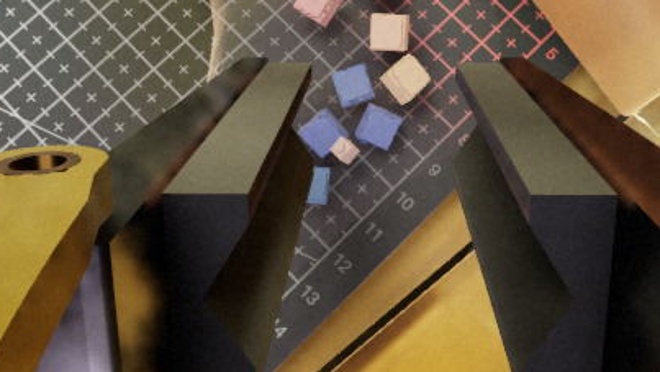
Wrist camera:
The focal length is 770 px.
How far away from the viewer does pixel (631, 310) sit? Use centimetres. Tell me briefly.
The camera is separated from pixel (631, 310) by 6.2 cm.
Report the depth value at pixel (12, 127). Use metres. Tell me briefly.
The camera sees pixel (12, 127) at a depth of 0.183 m.
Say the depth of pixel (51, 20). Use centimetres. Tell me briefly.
Looking through the camera, pixel (51, 20) is about 18.7 cm away.
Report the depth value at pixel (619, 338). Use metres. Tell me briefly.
Seen from the camera, pixel (619, 338) lies at a depth of 0.065 m.
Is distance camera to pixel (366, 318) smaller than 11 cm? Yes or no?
No
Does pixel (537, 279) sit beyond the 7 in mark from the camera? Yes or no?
No
